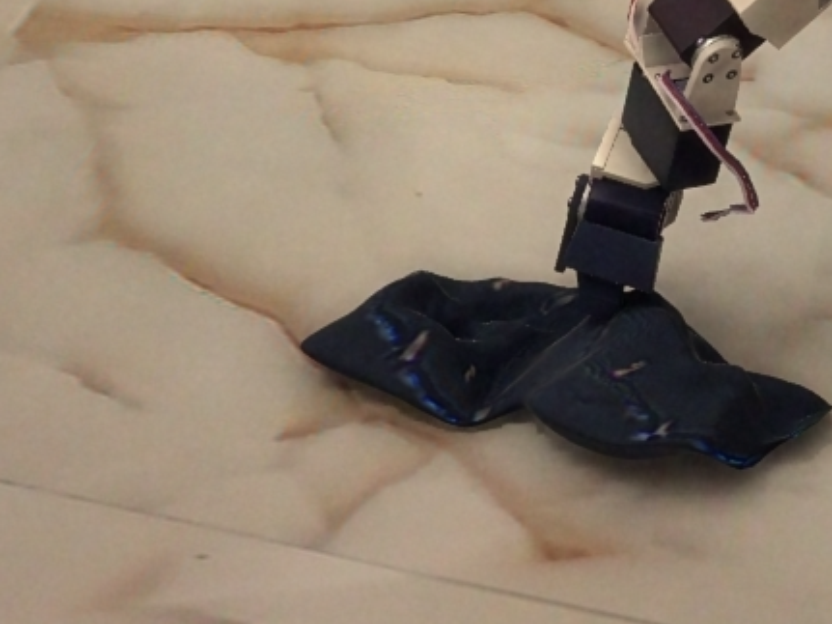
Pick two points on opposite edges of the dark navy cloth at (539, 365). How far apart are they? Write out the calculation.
True span ≈ 22.0 cm
Edge pixels: (301, 345), (812, 390)
Span in pixels = sqrt((812 - 301)^2 + (390 - 345)^2) = 513 px
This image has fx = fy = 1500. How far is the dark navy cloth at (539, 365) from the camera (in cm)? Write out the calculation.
Depth = focal length * true span / span in pixels = 1500 * 22.0 / 513 = 64.3 cm
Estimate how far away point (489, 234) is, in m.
0.710
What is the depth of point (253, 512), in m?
0.595
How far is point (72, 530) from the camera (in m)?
0.583
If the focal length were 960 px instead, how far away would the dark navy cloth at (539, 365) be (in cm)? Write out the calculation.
Depth = focal length * true span / span in pixels = 960 * 22.0 / 513 = 41.2 cm
